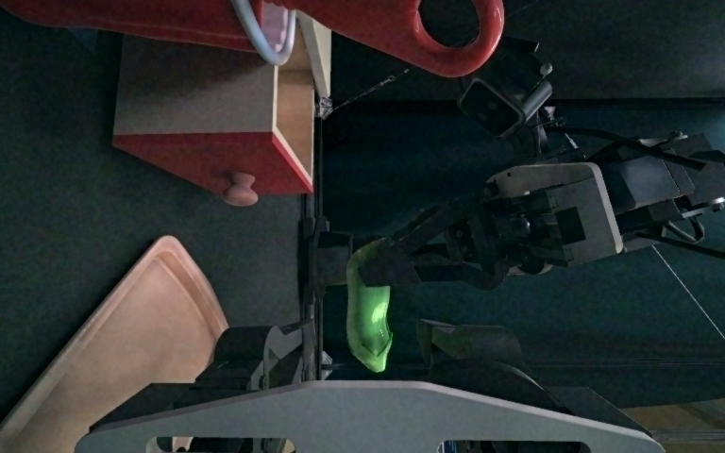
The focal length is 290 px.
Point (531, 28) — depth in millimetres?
543 mm

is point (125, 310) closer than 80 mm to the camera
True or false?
false

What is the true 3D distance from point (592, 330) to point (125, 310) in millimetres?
1059 mm

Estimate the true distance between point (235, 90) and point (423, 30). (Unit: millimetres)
119 mm

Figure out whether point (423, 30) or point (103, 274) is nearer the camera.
point (423, 30)

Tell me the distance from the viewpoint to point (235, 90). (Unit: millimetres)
158 mm

